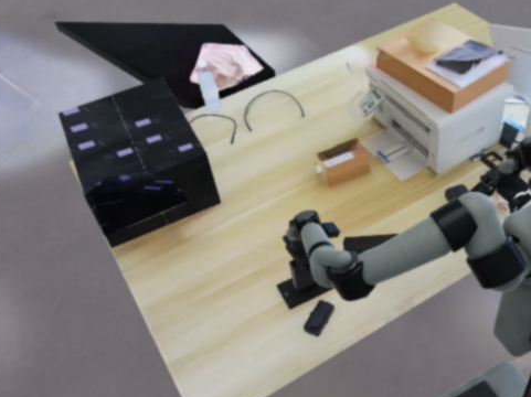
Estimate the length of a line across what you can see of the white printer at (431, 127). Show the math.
True span ~ 46.9 cm
Edges: (363, 118), (498, 137)
Apparent span = sqrt((498 - 363)**2 + (137 - 118)**2) = 136 px
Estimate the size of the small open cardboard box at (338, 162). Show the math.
True span ~ 18.5 cm
Edges: (317, 171), (367, 152)
Apparent span = sqrt((367 - 317)**2 + (171 - 152)**2) = 53 px
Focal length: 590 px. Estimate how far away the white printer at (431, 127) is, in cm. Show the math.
Distance from the camera = focal length * true span / apparent span = 590 * 46.9 / 136 = 203.5 cm
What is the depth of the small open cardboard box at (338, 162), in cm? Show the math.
Distance from the camera = focal length * true span / apparent span = 590 * 18.5 / 53 = 205.9 cm
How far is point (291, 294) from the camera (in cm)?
168.7
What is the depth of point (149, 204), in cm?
170.8
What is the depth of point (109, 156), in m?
1.851
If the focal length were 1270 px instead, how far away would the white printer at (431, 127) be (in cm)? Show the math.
Distance from the camera = focal length * true span / apparent span = 1270 * 46.9 / 136 = 438.0 cm
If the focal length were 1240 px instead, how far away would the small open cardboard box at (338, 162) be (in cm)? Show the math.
Distance from the camera = focal length * true span / apparent span = 1240 * 18.5 / 53 = 432.8 cm
